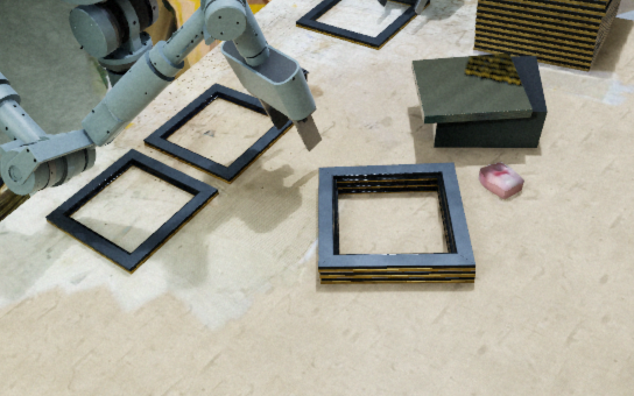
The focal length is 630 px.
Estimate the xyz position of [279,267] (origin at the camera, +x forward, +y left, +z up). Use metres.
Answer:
(0.935, 0.057, -0.103)

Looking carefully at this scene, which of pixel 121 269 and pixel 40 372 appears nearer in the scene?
pixel 40 372

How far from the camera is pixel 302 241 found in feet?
3.18

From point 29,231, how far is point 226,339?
41.7 cm

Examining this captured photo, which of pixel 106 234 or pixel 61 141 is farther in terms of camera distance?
pixel 106 234

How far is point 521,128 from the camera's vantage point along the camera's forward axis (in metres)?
1.08

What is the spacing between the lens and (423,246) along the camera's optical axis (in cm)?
95.7

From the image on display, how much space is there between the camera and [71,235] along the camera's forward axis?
0.99 m

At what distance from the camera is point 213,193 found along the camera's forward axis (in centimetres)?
104.0

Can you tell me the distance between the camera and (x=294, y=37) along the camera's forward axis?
4.595 feet

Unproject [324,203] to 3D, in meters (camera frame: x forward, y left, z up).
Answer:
(0.974, -0.010, -0.009)

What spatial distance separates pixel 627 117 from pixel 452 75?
30.1 cm

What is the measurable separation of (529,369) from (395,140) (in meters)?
0.47

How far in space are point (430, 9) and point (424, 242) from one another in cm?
68.4

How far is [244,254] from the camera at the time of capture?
95.5cm

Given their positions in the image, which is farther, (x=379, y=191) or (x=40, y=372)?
(x=379, y=191)

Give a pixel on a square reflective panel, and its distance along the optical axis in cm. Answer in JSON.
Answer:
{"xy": [442, 90], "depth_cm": 108.2}

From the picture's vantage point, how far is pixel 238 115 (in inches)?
47.58
